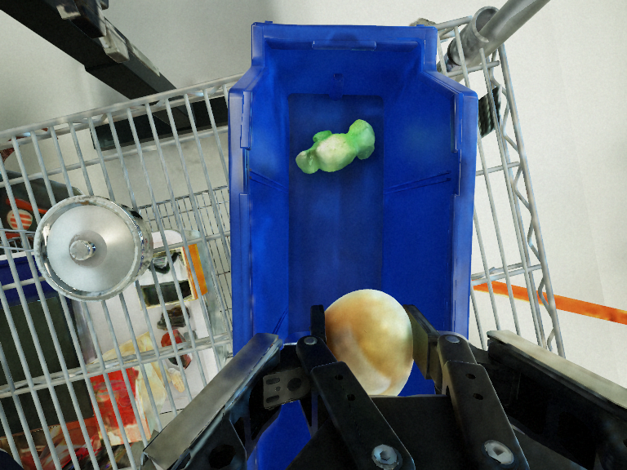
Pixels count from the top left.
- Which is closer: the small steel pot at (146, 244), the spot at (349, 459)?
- The spot at (349, 459).
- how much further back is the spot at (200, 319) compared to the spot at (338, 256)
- Approximately 43.6 centimetres.
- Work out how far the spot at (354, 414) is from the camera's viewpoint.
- Approximately 7.5 centimetres.
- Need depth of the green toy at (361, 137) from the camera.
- Approximately 25.8 centimetres.
